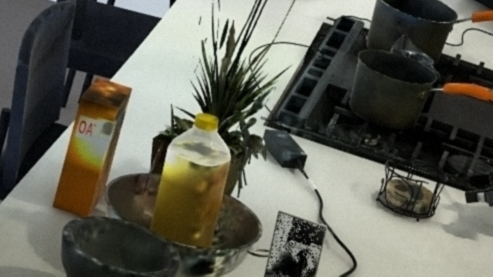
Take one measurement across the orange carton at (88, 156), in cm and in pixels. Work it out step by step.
Physical span ≈ 24.1 cm
Endpoints: (73, 213), (109, 81)
Span in pixels = √((109 − 73)² + (213 − 81)²) = 137 px
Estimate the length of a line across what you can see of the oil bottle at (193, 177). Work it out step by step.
Physical span ≈ 10.8 cm
Endpoints: (163, 171), (224, 185)
Span in pixels = √((224 − 163)² + (185 − 171)²) = 63 px
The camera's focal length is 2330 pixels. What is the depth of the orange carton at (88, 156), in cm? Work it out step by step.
Depth = focal length × physical span ÷ span in pixels = 2330 × 24.1 ÷ 137 = 409.9 cm
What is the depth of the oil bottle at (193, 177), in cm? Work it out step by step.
Depth = focal length × physical span ÷ span in pixels = 2330 × 10.8 ÷ 63 = 399.4 cm
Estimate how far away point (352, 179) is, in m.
4.575
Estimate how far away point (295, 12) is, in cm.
545.2
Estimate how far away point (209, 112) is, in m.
4.091
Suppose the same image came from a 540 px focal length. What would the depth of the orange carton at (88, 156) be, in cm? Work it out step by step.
Depth = focal length × physical span ÷ span in pixels = 540 × 24.1 ÷ 137 = 95.0 cm
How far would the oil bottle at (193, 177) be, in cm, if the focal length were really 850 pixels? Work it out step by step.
Depth = focal length × physical span ÷ span in pixels = 850 × 10.8 ÷ 63 = 145.7 cm
